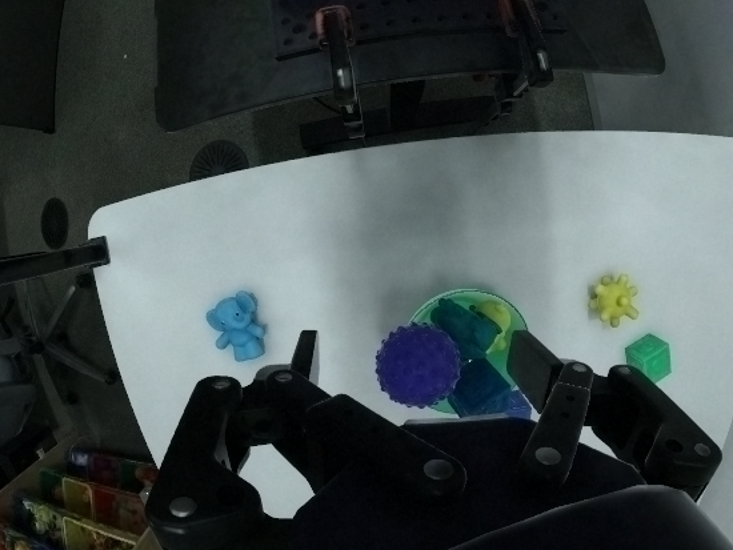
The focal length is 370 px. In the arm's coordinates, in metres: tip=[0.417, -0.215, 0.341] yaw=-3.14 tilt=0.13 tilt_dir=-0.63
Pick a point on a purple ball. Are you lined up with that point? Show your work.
Purple ball: pixel (428, 368)
Where the gripper would land: (396, 255)
Offset right in the picture ≈ 0.027 m
Offset up in the picture ≈ -0.076 m
Picture right, in the arm's axes = (cos(yaw), sin(yaw)) = (cos(-3.14), sin(-3.14)) = (-1.000, -0.002)
Picture up, in the arm's axes = (-sin(yaw), cos(yaw)) = (0.002, -1.000)
Move = offset right × picture right + offset up × picture up = 0.027 × (-1.000, -0.002) + (-0.076) × (0.002, -1.000) = (-0.027, 0.076) m
New position = tip + move = (0.417, -0.215) + (-0.027, 0.076) = (0.390, -0.139) m
Length of the move = √((-0.027)² + 0.076²) = 0.081 m
Lined up (within 0.02 m)? 0.081 ≥ 0.02, so no
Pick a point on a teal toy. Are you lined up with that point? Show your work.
Teal toy: pixel (477, 328)
Where the gripper would land: (396, 255)
Offset right in the picture ≈ 0.081 m
Offset up in the picture ≈ -0.054 m
Picture right, in the arm's axes = (cos(yaw), sin(yaw)) = (cos(-3.14), sin(-3.14)) = (-1.000, -0.002)
Picture up, in the arm's axes = (-sin(yaw), cos(yaw)) = (0.002, -1.000)
Move = offset right × picture right + offset up × picture up = 0.081 × (-1.000, -0.002) + (-0.054) × (0.002, -1.000) = (-0.081, 0.054) m
New position = tip + move = (0.417, -0.215) + (-0.081, 0.054) = (0.336, -0.161) m
Length of the move = √((-0.081)² + 0.054²) = 0.097 m
Lined up (within 0.02 m)? 0.097 ≥ 0.02, so no
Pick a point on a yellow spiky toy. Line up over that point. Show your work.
Yellow spiky toy: pixel (611, 298)
Where the gripper would land: (396, 255)
Offset right in the picture ≈ 0.283 m
Offset up in the picture ≈ -0.037 m
Picture right, in the arm's axes = (cos(yaw), sin(yaw)) = (cos(-3.14), sin(-3.14)) = (-1.000, -0.002)
Picture up, in the arm's axes = (-sin(yaw), cos(yaw)) = (0.002, -1.000)
Move = offset right × picture right + offset up × picture up = 0.283 × (-1.000, -0.002) + (-0.037) × (0.002, -1.000) = (-0.283, 0.036) m
New position = tip + move = (0.417, -0.215) + (-0.283, 0.036) = (0.134, -0.179) m
Length of the move = √((-0.283)² + 0.036²) = 0.285 m
Lined up before moving (within 0.02 m)? 0.285 ≥ 0.02, so no
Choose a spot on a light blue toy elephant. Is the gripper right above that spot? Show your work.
Light blue toy elephant: pixel (245, 346)
Where the gripper would land: (396, 255)
Offset right in the picture ≈ -0.193 m
Offset up in the picture ≈ -0.125 m
Picture right, in the arm's axes = (cos(yaw), sin(yaw)) = (cos(-3.14), sin(-3.14)) = (-1.000, -0.002)
Picture up, in the arm's axes = (-sin(yaw), cos(yaw)) = (0.002, -1.000)
Move = offset right × picture right + offset up × picture up = -0.193 × (-1.000, -0.002) + (-0.125) × (0.002, -1.000) = (0.193, 0.125) m
New position = tip + move = (0.417, -0.215) + (0.193, 0.125) = (0.610, -0.090) m
Length of the move = √(0.193² + 0.125²) = 0.230 m
Lined up (within 0.02 m)? 0.230 ≥ 0.02, so no
